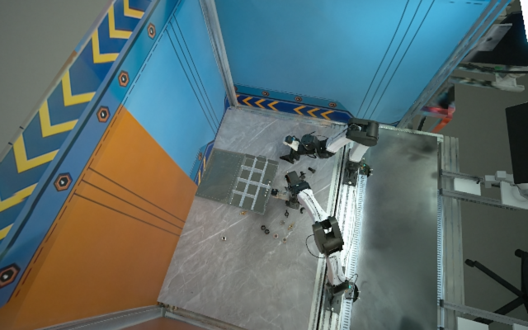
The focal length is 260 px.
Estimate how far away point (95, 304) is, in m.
0.822
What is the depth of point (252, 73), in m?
1.411
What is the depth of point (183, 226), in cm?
136.4
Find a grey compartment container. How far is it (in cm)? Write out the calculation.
Position in the image: (219, 180)
Edge pixels: (203, 169), (271, 187)
Size in the image = sqrt((271 - 203)^2 + (187 - 169)^2) = 70 px
Real size: about 40.5 cm
Depth = focal length * real size / size in the image = 260 * 40.5 / 70 = 150.4 cm
